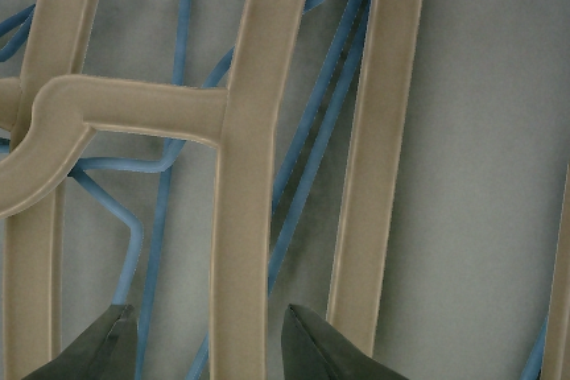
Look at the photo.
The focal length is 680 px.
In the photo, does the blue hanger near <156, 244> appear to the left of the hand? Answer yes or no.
yes
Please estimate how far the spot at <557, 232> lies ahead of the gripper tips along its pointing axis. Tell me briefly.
4.6 centimeters forward.
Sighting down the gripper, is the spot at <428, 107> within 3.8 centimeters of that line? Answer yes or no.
no
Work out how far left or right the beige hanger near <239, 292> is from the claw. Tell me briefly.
Around 0.7 centimeters to the right.
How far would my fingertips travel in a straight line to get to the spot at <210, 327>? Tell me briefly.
The fingertips are 4.3 centimeters from the spot at <210, 327>.
